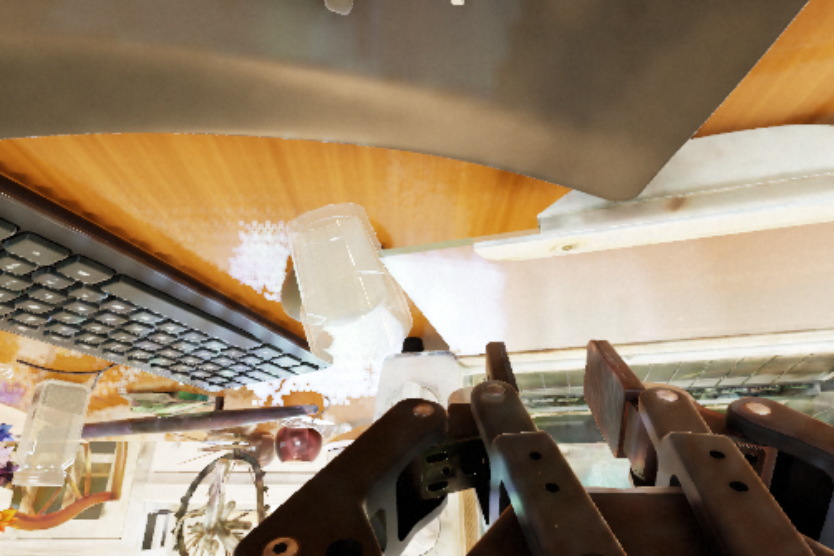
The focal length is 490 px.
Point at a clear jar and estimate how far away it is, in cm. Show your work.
Location: (60, 440)
Opposite edges: (41, 471), (64, 380)
Apparent span = sqrt((64 - 41)^2 + (471 - 380)^2) = 94 px
True span ≈ 9.1 cm
Distance from the camera = focal length * true span / apparent span = 490 * 9.1 / 94 = 47.4 cm
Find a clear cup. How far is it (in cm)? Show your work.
Location: (368, 302)
Opposite edges: (319, 207), (370, 360)
Apparent span = sqrt((370 - 319)^2 + (360 - 207)^2) = 161 px
True span ≈ 7.3 cm
Distance from the camera = focal length * true span / apparent span = 490 * 7.3 / 161 = 22.2 cm
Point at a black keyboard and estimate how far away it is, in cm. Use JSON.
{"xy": [12, 249], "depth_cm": 23.1}
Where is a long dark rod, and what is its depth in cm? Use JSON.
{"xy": [203, 420], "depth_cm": 57.0}
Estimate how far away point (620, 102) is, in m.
0.15
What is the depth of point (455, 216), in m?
0.24
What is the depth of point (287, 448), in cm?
71.6
